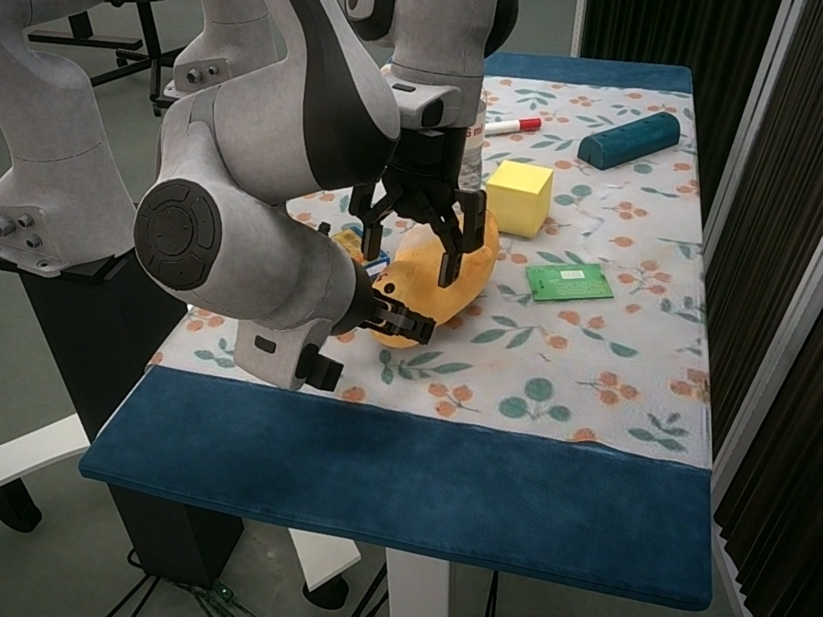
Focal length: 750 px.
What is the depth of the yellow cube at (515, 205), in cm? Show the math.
Real span ≈ 9.7 cm
Edges: (510, 233), (523, 163)
Apparent span = √((523 − 510)² + (233 − 163)²) = 71 px
Distance = focal length × real span ÷ apparent span = 750 × 9.7 ÷ 71 = 102.5 cm
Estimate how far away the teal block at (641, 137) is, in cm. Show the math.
Real span ≈ 17.4 cm
Edges: (579, 158), (679, 125)
Apparent span = √((679 − 579)² + (158 − 125)²) = 105 px
Distance = focal length × real span ÷ apparent span = 750 × 17.4 ÷ 105 = 124.3 cm
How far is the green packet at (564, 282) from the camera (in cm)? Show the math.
Real span ≈ 9.5 cm
Edges: (529, 283), (606, 281)
Apparent span = √((606 − 529)² + (283 − 281)²) = 77 px
Distance = focal length × real span ÷ apparent span = 750 × 9.5 ÷ 77 = 92.5 cm
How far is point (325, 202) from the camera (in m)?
1.083
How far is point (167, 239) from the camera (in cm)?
48.5
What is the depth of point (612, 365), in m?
0.809
